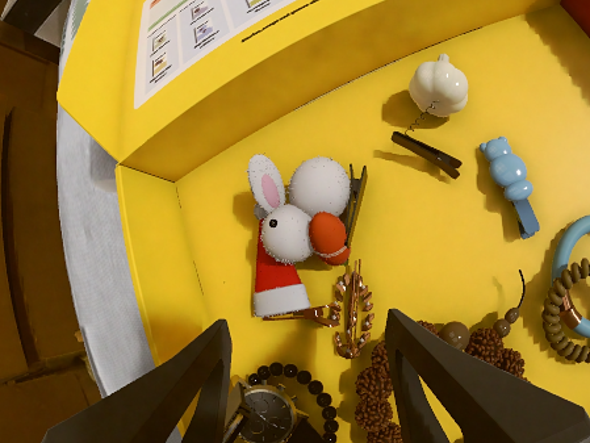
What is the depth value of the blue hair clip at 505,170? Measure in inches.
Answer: The depth is 5.3 in.
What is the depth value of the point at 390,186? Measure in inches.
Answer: The depth is 6.7 in.
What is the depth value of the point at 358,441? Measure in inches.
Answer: The depth is 6.1 in.
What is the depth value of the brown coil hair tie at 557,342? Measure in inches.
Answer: The depth is 4.5 in.
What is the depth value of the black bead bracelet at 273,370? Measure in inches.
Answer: The depth is 6.7 in.
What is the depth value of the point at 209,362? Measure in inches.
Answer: The depth is 3.4 in.
